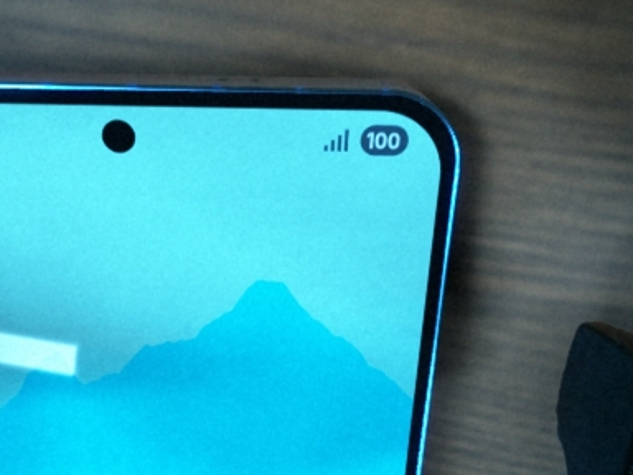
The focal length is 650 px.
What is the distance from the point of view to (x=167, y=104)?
0.06 m

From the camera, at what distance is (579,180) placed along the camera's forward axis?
7.9 centimetres

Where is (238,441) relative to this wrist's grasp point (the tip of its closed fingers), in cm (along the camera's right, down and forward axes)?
(0.9, 0.9, 0.5)

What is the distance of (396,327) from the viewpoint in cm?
7.5

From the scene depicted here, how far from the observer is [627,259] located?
0.08m

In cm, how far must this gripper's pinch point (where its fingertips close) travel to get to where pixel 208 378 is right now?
0.6

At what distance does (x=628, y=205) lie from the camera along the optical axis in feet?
0.27

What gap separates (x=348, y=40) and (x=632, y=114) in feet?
0.11

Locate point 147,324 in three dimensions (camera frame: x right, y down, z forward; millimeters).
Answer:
(-19, 10, 73)

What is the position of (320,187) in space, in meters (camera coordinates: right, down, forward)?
(0.000, -0.005, 0.068)

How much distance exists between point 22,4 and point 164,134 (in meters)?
0.02

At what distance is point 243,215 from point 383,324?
0.02 m

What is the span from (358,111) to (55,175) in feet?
0.10

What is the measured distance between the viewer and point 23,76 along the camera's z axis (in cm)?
6.6

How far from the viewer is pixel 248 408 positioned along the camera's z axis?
7.9cm

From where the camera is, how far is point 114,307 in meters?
0.07

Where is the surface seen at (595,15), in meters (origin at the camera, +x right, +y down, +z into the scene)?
(0.030, -0.024, 0.072)

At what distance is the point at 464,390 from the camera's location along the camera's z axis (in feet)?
0.29

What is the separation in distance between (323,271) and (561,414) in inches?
1.27
